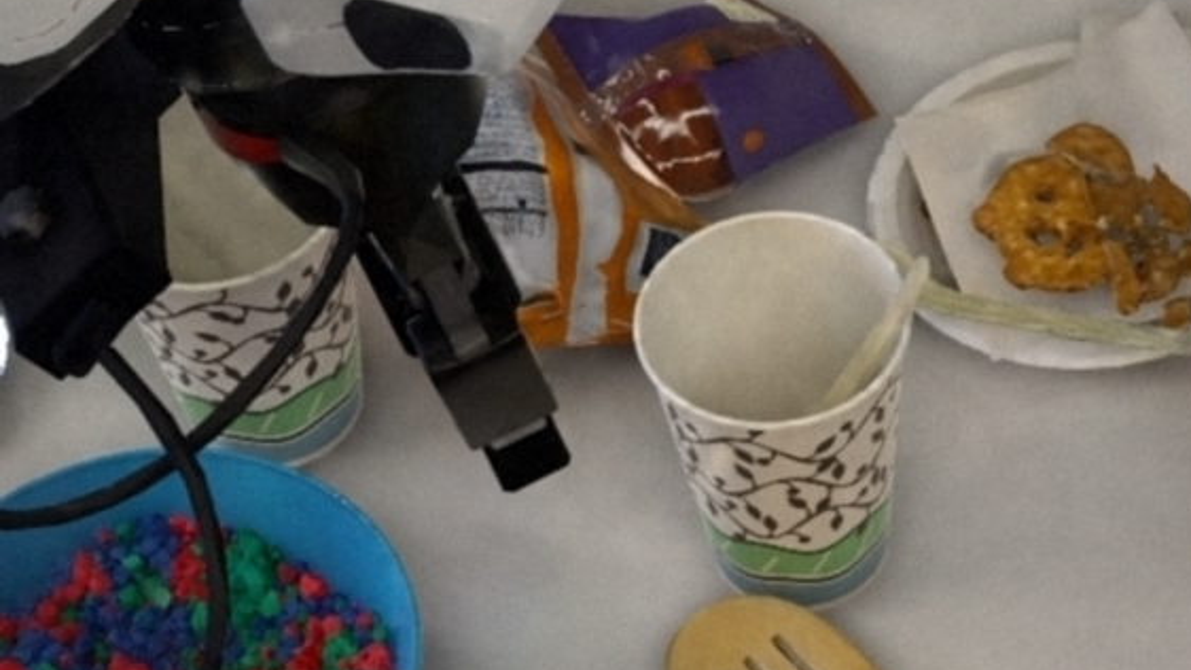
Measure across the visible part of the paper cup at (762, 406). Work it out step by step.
Real span ≈ 7.7 cm
Endpoints: (659, 396), (898, 421)
Span in pixels = √((898 - 659)² + (421 - 396)²) = 240 px
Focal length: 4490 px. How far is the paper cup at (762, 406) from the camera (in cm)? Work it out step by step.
Depth = focal length · real span / span in pixels = 4490 · 7.7 / 240 = 144.1 cm
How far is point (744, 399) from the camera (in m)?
1.48
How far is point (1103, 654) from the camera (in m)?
1.45
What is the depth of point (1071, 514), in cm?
148.7
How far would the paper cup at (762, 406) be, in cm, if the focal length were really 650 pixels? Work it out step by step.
Depth = focal length · real span / span in pixels = 650 · 7.7 / 240 = 20.9 cm
